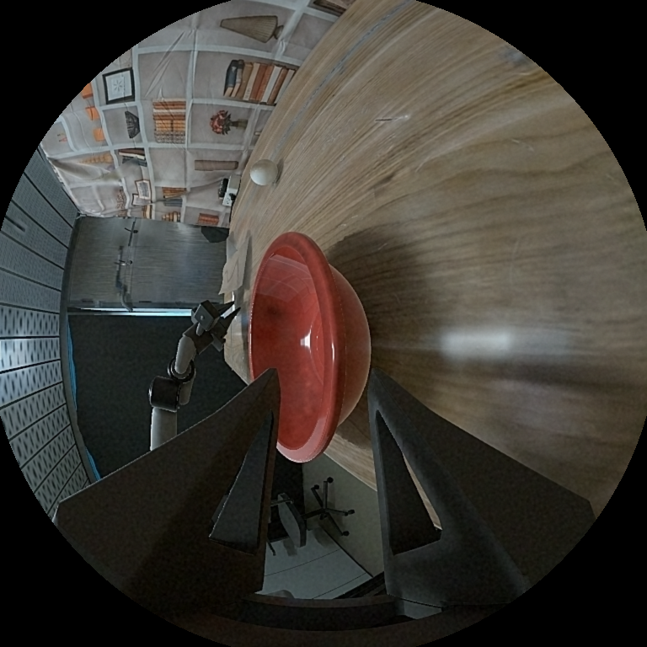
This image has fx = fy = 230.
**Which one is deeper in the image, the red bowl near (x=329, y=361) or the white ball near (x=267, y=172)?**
the white ball

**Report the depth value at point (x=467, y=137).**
0.077 metres

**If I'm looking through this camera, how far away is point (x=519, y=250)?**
0.068 metres

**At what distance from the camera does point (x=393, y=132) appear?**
0.120 metres

